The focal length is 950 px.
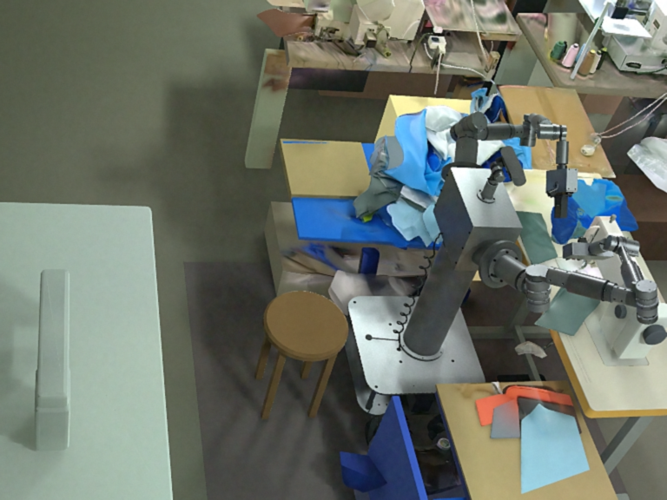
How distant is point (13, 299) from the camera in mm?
2950

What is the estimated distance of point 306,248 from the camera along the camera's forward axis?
4.188 metres

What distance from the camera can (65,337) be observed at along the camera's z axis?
259.0 centimetres

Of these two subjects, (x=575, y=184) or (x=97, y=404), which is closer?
(x=97, y=404)

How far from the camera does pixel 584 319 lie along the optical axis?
11.216 ft

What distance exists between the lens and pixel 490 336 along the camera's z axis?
4272 millimetres

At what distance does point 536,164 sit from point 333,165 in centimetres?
87.0

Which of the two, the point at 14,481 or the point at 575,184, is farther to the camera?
the point at 575,184

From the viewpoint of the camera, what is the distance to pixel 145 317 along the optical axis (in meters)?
3.013

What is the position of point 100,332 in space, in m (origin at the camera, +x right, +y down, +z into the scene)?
(-0.718, 0.256, 2.933)

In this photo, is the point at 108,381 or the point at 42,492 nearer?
the point at 42,492

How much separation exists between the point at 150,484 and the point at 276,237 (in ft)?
5.748

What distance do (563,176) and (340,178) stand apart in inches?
40.20

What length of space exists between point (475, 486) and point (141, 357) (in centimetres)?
116.1

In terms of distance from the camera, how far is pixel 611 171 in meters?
4.162

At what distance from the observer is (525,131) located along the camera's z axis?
3730mm

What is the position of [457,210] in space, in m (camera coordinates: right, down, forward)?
(0.423, -0.135, 3.255)
